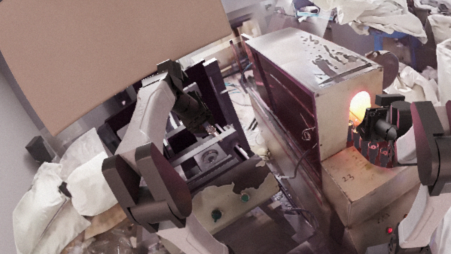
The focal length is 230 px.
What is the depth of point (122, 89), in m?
0.608
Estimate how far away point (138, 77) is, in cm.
61.6
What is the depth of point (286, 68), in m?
0.805
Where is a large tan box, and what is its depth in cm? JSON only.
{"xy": [65, 18], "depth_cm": 43.8}
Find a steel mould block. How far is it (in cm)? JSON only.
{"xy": [215, 152], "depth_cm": 85.6}
